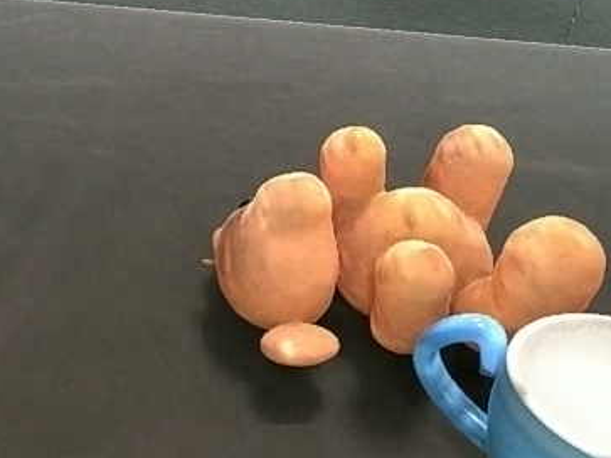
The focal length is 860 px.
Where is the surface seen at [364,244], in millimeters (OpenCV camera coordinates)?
(19, 5, 310)

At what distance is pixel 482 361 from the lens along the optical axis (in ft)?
0.81

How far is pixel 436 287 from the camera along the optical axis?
0.912 ft

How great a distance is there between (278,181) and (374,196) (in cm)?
4.1

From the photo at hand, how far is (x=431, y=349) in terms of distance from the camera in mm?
251

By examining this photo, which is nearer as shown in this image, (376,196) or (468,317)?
(468,317)

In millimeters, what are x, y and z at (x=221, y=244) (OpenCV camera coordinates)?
(-30, 6, 306)

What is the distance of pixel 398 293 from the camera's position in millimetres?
279

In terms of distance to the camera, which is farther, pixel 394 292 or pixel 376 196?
pixel 376 196

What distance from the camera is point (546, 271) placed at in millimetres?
284

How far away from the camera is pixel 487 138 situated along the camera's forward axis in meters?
0.33

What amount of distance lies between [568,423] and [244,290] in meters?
0.10

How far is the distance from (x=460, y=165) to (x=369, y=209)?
3.7 cm

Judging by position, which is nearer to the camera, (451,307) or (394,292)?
(394,292)

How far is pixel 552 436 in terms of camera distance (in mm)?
217

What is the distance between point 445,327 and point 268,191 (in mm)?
79

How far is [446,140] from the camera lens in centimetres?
33.3
